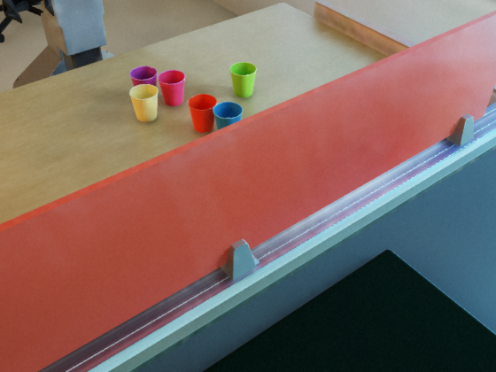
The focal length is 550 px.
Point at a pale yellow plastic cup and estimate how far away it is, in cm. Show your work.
Pixel: (149, 93)
Edges: (143, 84), (143, 122)
Span in the image = 122 - 84 = 38 px
Actual span ≈ 10.3 cm
Depth = focal length · actual span / span in the image = 550 · 10.3 / 38 = 149.1 cm
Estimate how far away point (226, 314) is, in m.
1.00
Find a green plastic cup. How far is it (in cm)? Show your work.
Pixel: (242, 74)
Edges: (243, 62), (243, 97)
Span in the image = 97 - 62 = 35 px
Actual span ≈ 10.3 cm
Depth = focal length · actual span / span in the image = 550 · 10.3 / 35 = 161.9 cm
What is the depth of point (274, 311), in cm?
99.1
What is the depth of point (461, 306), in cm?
99.9
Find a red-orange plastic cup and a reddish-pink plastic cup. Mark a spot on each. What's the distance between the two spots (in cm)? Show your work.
Red-orange plastic cup: at (200, 104), depth ≈ 145.9 cm
Reddish-pink plastic cup: at (169, 88), depth ≈ 149.4 cm
Gap across the image ≈ 9.9 cm
Depth gap = 149.4 - 145.9 = 3.5 cm
Distance = √(gap across the image² + depth gap²) = √(9.9² + 3.5²) = 10.5 cm
